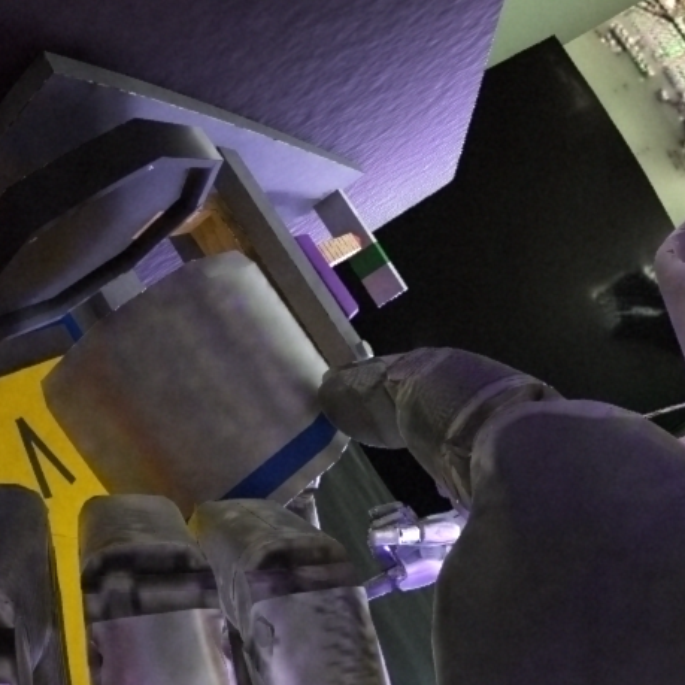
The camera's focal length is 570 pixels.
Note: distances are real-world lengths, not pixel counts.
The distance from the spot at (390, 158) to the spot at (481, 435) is 0.38 m.
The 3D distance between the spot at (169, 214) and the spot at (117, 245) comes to 0.02 m.
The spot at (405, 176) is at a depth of 0.52 m.
